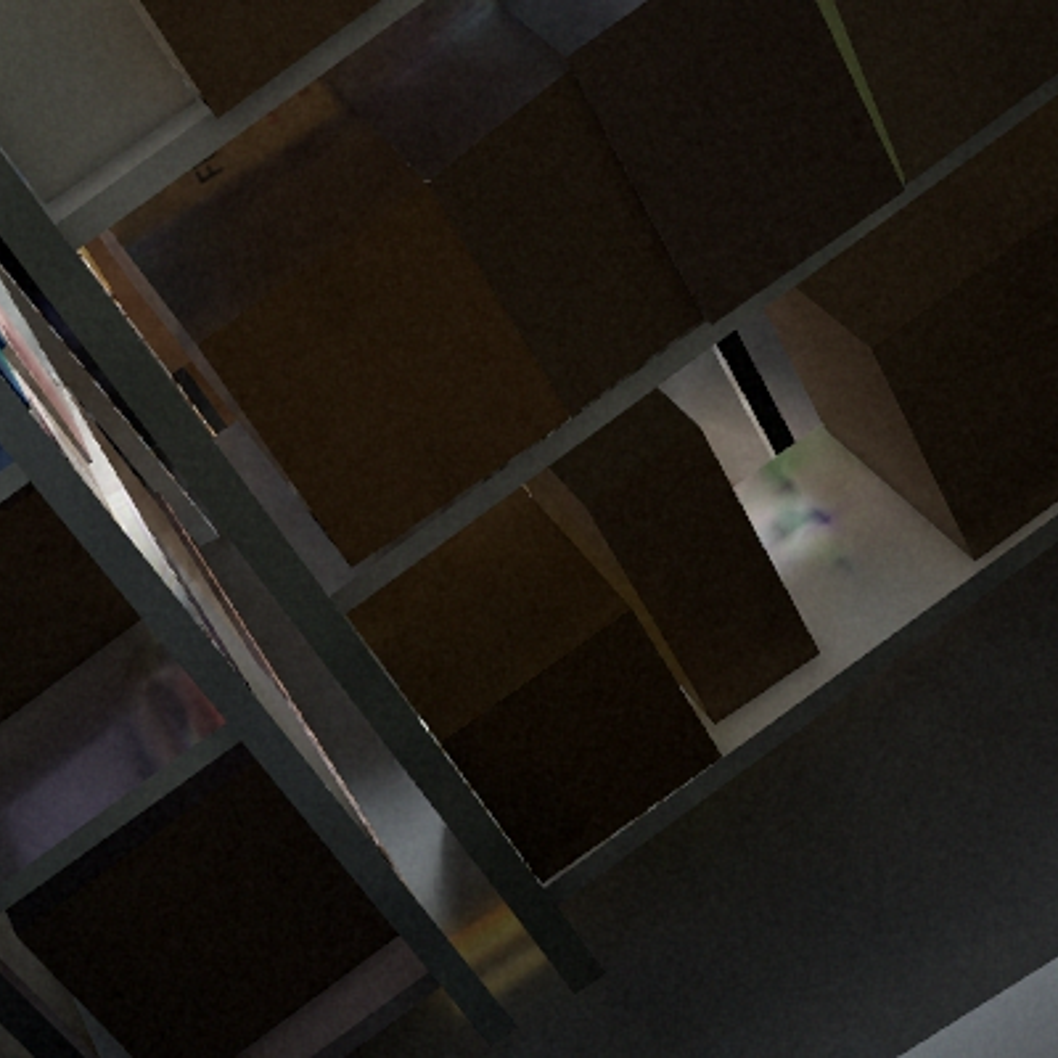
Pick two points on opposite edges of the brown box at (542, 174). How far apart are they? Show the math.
Physical span ≈ 14.3 cm
Endpoints: (460, 235), (602, 130)
Apparent span = √((602 - 460)² + (235 - 130)²) = 177 px
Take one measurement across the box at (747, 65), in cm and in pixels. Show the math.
Physical span ≈ 19.9 cm
Endpoints: (616, 153), (822, 16)
Apparent span = √((822 - 616)² + (153 - 16)²) = 247 px
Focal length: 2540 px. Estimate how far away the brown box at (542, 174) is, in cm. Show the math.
Distance from the camera = focal length · physical span / apparent span = 2540 · 14.3 / 177 = 205.2 cm
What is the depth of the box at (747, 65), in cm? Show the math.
Distance from the camera = focal length · physical span / apparent span = 2540 · 19.9 / 247 = 204.6 cm
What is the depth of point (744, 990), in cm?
241.8
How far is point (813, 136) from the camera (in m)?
2.095
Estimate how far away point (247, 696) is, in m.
2.191
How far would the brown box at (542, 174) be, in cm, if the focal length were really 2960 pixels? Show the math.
Distance from the camera = focal length · physical span / apparent span = 2960 · 14.3 / 177 = 239.1 cm
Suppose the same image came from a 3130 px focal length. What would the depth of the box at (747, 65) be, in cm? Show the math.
Distance from the camera = focal length · physical span / apparent span = 3130 · 19.9 / 247 = 252.2 cm
